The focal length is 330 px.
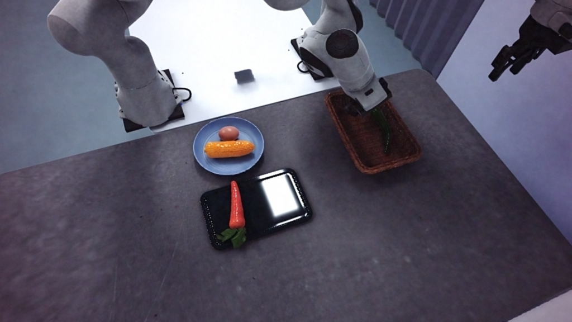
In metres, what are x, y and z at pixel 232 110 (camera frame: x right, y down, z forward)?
(-0.168, -0.158, 1.020)

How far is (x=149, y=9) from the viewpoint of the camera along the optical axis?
1.26 metres

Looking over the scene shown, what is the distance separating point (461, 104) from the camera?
1961 millimetres

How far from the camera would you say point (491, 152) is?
991mm

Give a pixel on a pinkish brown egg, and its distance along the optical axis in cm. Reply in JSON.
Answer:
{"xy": [231, 132], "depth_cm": 92.5}

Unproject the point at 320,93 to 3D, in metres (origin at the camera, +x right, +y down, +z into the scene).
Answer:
(0.114, -0.222, 1.081)

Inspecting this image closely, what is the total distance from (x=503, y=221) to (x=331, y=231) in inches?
18.42

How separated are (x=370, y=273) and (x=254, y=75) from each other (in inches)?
27.96

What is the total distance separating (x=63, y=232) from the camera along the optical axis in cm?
80.0

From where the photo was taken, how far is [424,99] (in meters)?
1.09

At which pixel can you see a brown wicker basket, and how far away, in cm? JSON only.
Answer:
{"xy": [332, 107], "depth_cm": 98.4}

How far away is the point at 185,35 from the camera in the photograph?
1.19 meters

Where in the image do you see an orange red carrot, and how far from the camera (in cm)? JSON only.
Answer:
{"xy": [239, 219], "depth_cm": 79.8}

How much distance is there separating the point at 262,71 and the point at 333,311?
2.519 feet

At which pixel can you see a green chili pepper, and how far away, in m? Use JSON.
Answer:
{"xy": [374, 113], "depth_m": 0.995}

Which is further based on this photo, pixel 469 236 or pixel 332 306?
pixel 469 236

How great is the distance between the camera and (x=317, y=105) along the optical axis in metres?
1.05

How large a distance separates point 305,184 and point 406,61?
1.78 m

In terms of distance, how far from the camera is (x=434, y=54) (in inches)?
83.41

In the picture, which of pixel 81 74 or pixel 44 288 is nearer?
pixel 44 288

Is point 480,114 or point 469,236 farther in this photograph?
point 480,114
